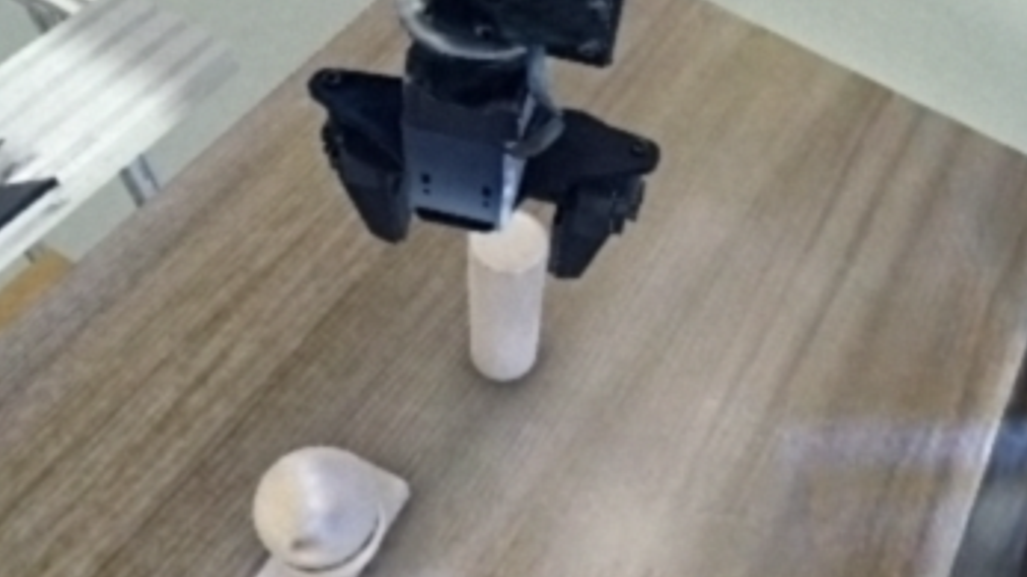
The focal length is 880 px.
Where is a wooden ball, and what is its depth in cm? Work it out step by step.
Position in the image: (303, 501)
Edge pixels: (255, 507), (378, 507)
Apparent size = 378 - 255 = 123 px
True size: about 4.1 cm
Distance from the camera = focal length * true size / apparent size = 880 * 4.1 / 123 = 29.3 cm
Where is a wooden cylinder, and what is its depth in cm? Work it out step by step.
Position in the image: (510, 276)
Edge pixels: (470, 295), (540, 295)
Apparent size = 540 - 470 = 70 px
True size: about 2.7 cm
Distance from the camera = focal length * true size / apparent size = 880 * 2.7 / 70 = 33.9 cm
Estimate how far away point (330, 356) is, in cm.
39.5
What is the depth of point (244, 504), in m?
0.36
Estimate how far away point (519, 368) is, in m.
0.39
